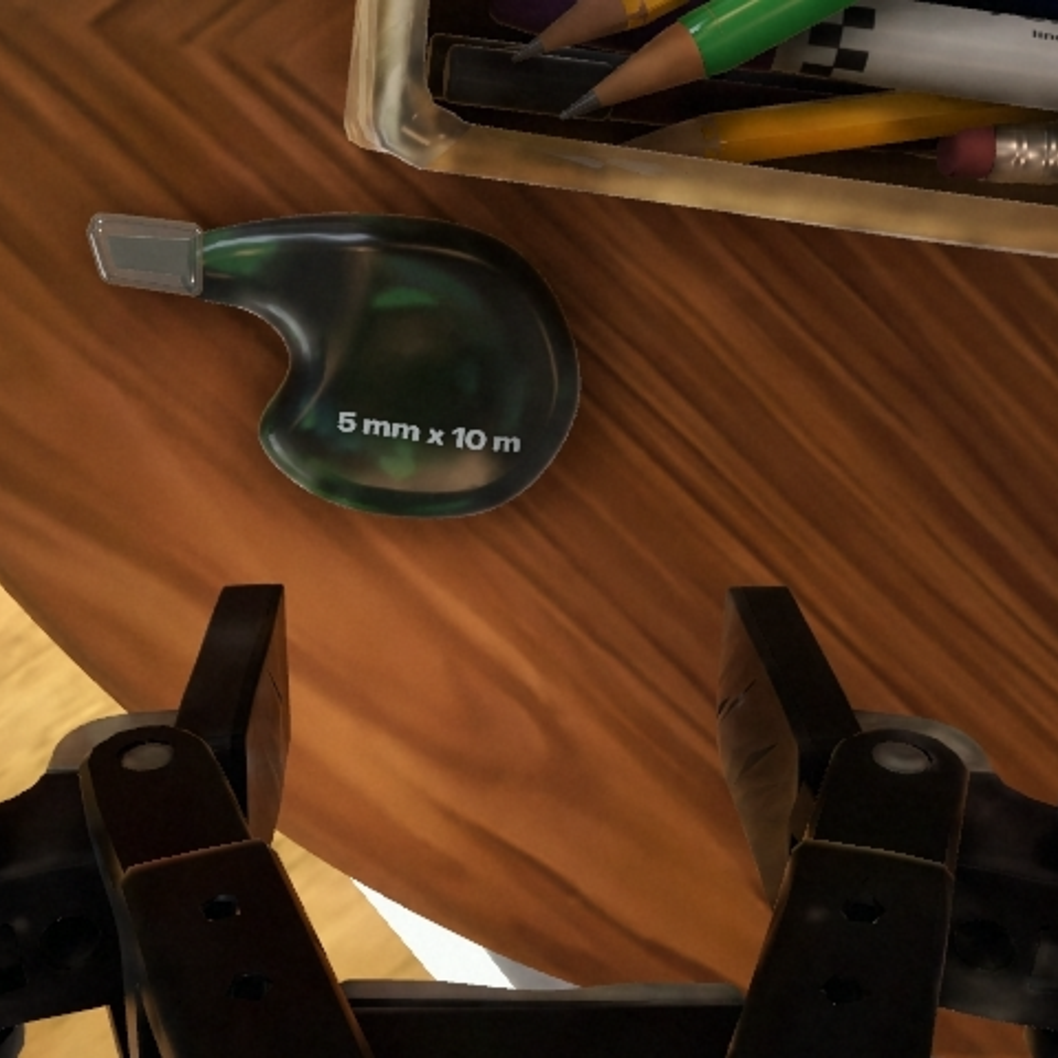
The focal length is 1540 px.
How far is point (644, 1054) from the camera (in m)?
0.10
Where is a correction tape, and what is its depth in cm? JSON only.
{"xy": [470, 342], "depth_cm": 25.2}
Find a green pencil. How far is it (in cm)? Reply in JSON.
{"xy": [706, 51], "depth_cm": 19.1}
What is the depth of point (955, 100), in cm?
21.2
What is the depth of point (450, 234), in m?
0.25
